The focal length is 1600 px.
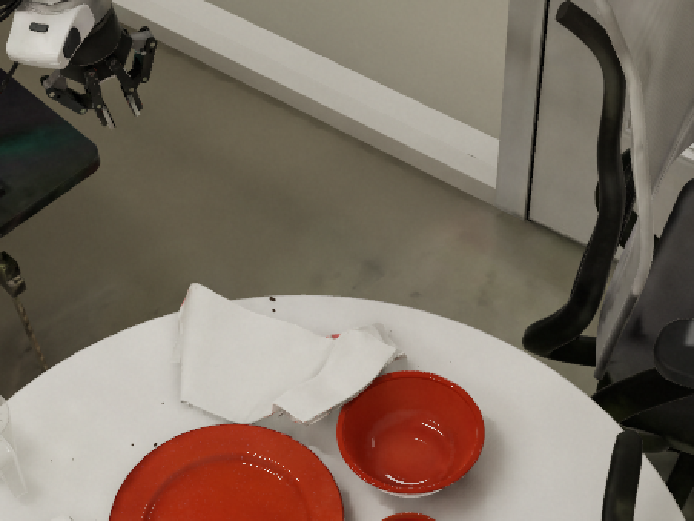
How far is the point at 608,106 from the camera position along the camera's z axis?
1822mm

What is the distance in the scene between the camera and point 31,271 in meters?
2.995

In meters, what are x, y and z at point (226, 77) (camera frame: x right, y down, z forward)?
(-0.248, -0.373, 3.312)

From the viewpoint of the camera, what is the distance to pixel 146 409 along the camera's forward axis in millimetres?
1887

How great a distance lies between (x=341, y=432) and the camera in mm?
1783

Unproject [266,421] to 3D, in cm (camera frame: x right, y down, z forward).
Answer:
(-9.5, 18.9, 187.0)

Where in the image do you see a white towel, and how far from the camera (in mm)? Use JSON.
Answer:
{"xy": [297, 361], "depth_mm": 1880}

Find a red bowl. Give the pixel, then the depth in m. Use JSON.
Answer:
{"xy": [410, 426], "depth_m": 1.853}

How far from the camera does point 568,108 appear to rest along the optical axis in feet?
9.052

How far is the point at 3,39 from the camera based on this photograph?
3.410 m

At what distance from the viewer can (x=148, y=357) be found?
193.6cm

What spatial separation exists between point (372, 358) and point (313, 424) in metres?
0.111

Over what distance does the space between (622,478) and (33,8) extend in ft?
2.580

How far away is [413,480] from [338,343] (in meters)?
0.183

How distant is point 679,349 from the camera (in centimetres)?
194.7
